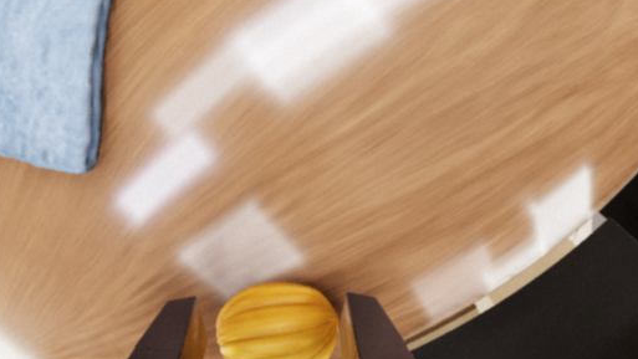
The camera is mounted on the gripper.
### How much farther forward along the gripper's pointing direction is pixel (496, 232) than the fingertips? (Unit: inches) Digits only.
0.5

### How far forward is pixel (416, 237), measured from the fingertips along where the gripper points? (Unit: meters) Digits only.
0.012

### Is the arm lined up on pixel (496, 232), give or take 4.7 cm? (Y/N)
N

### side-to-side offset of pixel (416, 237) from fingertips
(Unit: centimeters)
5.4 to the right

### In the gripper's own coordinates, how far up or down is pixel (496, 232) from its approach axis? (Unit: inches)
1.0 up

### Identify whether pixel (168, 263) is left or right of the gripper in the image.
left

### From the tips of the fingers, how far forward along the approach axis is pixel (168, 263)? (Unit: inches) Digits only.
0.5

